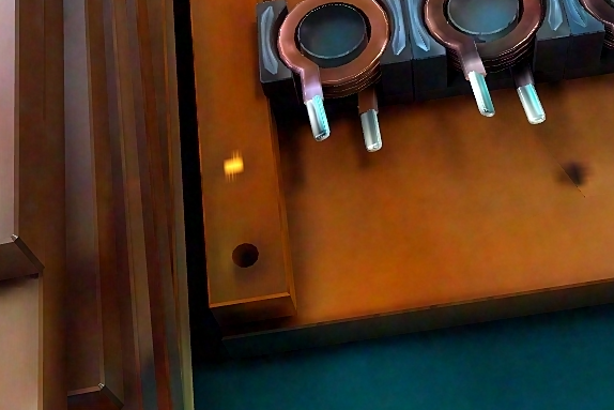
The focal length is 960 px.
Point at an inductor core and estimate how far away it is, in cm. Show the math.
Pixel: (373, 50)
Edges: (261, 84), (412, 61)
Span in the image = sqrt((412 - 261)**2 + (84 - 61)**2) = 153 px
Actual span ~ 3.3 cm
Depth = focal length * actual span / span in the image = 960 * 3.3 / 153 = 20.7 cm
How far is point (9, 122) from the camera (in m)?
0.137
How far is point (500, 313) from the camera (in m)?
0.198
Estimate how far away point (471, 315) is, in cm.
19.8
